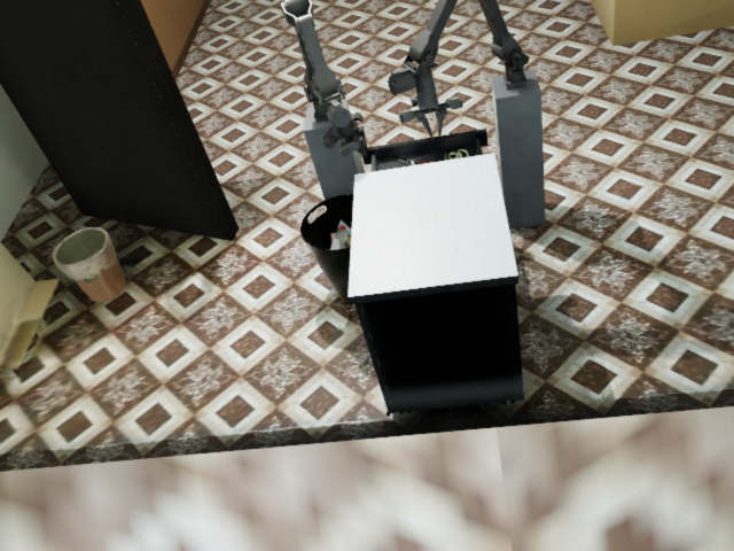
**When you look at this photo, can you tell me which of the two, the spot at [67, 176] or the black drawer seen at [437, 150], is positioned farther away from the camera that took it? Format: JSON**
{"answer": "spot at [67, 176]"}

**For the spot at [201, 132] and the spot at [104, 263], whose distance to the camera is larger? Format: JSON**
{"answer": "spot at [201, 132]"}

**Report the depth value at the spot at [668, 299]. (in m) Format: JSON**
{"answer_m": 2.2}

